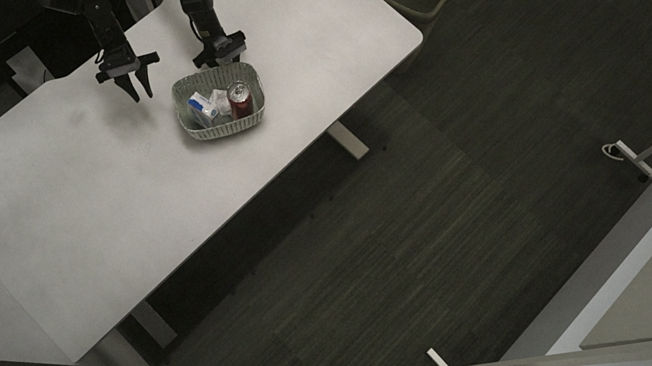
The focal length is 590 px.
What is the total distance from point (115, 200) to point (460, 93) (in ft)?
4.892

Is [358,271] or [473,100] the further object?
[473,100]

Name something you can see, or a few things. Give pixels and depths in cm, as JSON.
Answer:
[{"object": "red soda can", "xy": [245, 106], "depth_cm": 137.6}, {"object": "green basket", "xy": [197, 129], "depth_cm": 148.4}]

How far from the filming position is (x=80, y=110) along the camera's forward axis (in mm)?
1489

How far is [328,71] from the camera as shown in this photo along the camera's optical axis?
1.553 m

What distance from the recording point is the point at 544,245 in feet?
7.216

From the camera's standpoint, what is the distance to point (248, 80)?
150.9 centimetres

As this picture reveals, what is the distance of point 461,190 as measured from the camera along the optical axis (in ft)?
7.395

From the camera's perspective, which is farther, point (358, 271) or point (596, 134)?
point (596, 134)

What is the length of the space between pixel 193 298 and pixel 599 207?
5.147ft

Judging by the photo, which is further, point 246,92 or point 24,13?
point 24,13

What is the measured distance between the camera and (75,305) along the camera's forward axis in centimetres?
133.7

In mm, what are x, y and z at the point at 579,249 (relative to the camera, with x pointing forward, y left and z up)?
(2200, -956, -250)

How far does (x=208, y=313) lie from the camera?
6.785 feet

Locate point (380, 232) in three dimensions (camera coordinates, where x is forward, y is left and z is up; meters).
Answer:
(2.188, -0.203, -0.186)

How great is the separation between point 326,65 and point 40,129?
740 millimetres

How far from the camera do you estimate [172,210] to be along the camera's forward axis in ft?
4.647

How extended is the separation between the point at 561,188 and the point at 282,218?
1086mm
